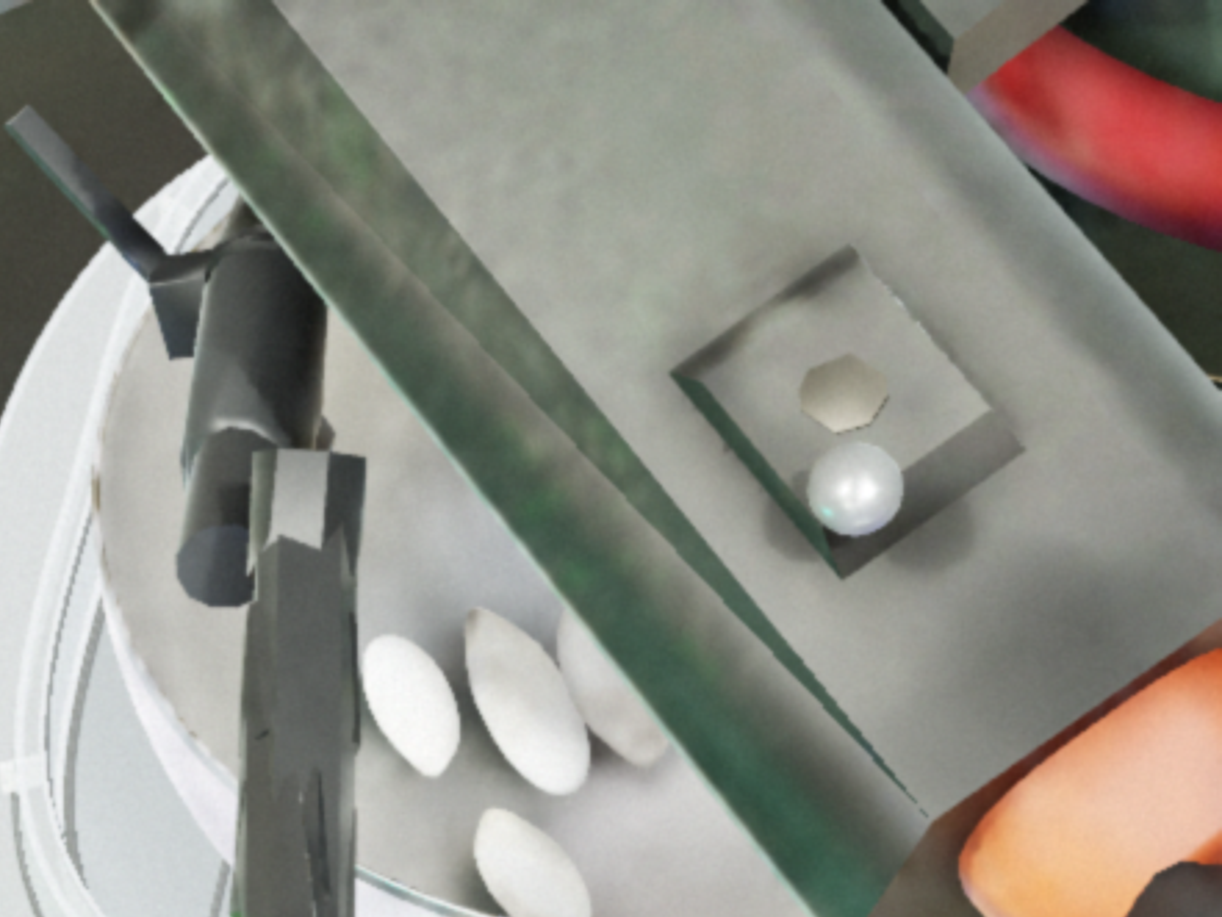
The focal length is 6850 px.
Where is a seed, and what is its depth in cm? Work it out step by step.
Position in the image: (497, 671)
Edge pixels: (476, 606), (569, 792)
Size in the image = √((569 - 476)² + (792 - 606)²) = 208 px
Physical size ≈ 2.3 cm
Depth = focal length × physical size / size in the image = 6850 × 2.3 / 208 = 75.7 cm
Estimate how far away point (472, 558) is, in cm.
74.5
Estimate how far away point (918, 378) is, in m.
0.46
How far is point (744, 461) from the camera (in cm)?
46.6
